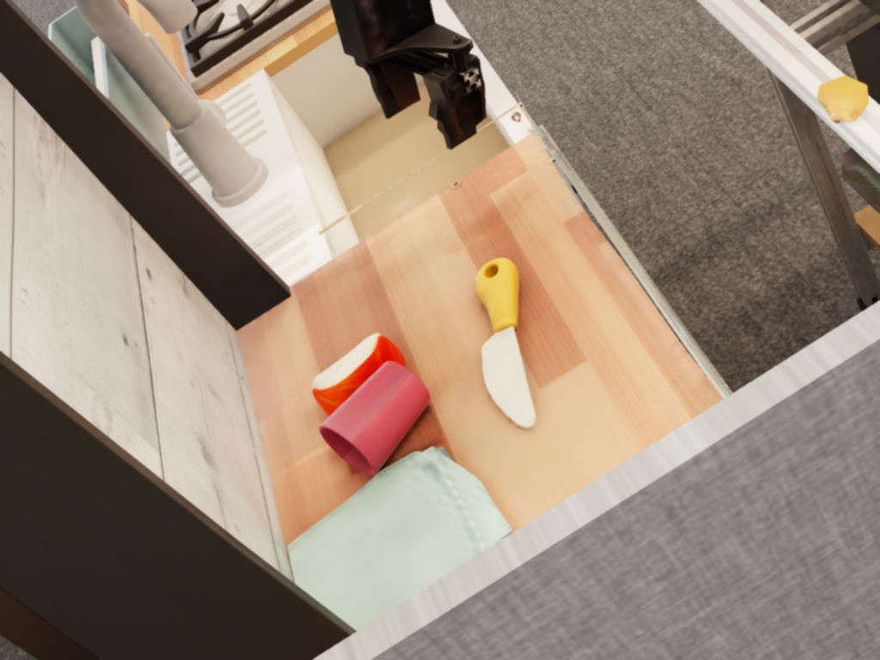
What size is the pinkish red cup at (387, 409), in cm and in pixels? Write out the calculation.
Actual span ~ 6.5 cm
Edge pixels: (340, 457), (418, 379)
Span in pixels = sqrt((418 - 340)**2 + (457 - 379)**2) = 110 px
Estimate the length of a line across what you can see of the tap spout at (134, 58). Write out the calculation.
Actual span ~ 2.7 cm
Edge pixels: (123, 68), (152, 45)
Span in pixels = sqrt((152 - 123)**2 + (68 - 45)**2) = 37 px
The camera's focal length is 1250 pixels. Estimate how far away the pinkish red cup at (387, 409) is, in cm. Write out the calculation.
Depth = focal length * actual span / span in pixels = 1250 * 6.5 / 110 = 73.9 cm
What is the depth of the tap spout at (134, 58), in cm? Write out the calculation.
Depth = focal length * actual span / span in pixels = 1250 * 2.7 / 37 = 91.2 cm
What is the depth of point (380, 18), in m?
0.67
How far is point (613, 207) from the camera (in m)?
1.59
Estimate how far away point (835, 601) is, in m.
0.42
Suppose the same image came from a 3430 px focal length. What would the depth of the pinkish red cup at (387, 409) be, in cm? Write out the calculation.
Depth = focal length * actual span / span in pixels = 3430 * 6.5 / 110 = 202.7 cm
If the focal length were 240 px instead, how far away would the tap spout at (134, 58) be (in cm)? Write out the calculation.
Depth = focal length * actual span / span in pixels = 240 * 2.7 / 37 = 17.5 cm
